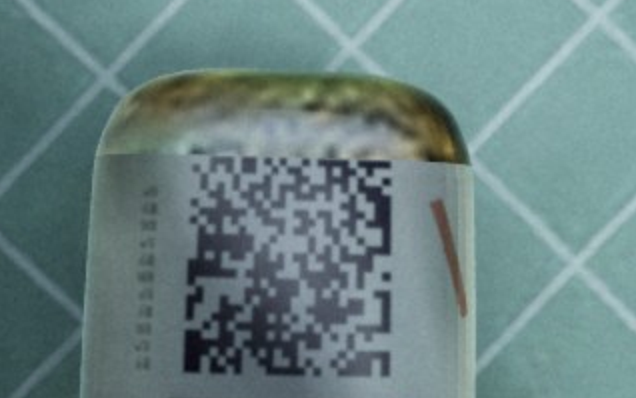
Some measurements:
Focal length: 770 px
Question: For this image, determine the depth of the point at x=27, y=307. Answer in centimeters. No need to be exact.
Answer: Around 19 cm.

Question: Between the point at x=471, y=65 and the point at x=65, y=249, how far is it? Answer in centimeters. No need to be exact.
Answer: Somewhere around 11 cm.

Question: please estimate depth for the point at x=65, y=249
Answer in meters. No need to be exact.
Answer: Maybe 0.19 m.

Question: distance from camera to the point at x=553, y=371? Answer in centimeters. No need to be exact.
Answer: Somewhere near 19 cm.

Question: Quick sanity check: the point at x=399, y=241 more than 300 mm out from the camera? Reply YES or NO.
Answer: NO

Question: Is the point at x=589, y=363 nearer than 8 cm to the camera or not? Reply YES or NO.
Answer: NO

